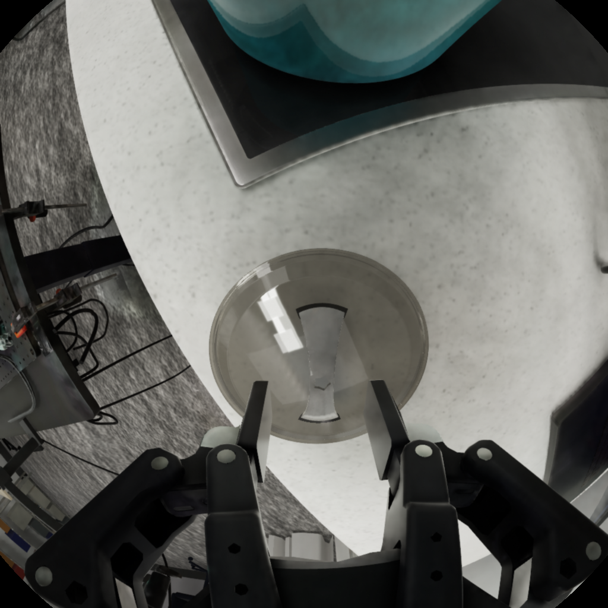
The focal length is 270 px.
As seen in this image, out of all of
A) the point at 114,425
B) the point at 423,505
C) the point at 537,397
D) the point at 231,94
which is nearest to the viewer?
the point at 423,505

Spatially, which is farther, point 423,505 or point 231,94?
point 231,94

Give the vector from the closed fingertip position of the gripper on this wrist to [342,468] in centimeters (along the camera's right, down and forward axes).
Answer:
(2.0, 7.3, 5.1)

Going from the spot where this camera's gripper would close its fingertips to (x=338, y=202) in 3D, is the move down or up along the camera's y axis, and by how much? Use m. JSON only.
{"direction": "up", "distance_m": 0.085}

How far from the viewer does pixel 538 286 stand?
0.122 meters

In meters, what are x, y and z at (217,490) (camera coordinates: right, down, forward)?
(-0.021, 0.045, 0.052)

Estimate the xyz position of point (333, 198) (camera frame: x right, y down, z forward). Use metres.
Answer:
(0.013, -0.046, 0.112)

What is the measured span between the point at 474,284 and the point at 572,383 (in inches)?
6.51

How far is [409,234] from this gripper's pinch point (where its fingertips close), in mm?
84

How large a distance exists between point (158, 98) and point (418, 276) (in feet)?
0.522

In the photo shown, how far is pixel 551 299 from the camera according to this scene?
4.87 inches

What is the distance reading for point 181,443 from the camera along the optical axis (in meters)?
1.315

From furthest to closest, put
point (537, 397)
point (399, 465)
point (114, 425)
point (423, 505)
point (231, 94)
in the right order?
point (114, 425) → point (537, 397) → point (231, 94) → point (399, 465) → point (423, 505)

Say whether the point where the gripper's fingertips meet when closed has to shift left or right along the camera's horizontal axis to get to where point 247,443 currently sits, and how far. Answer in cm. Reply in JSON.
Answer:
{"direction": "left", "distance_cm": 2.3}

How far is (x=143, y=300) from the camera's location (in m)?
1.054

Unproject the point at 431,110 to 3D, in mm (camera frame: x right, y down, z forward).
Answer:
(59, -89, 93)

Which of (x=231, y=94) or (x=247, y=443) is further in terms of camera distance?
(x=231, y=94)

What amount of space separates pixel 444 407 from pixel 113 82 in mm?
278

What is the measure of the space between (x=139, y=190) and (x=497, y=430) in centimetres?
28.1

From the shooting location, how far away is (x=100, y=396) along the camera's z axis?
1242mm

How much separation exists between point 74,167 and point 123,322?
814 mm

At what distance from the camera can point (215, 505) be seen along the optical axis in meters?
0.048

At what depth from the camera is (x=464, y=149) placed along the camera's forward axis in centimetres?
10.2

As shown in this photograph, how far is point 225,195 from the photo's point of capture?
0.367 feet

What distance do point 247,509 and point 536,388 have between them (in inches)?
8.34

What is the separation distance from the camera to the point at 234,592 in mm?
26

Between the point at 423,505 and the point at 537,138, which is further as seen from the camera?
the point at 537,138
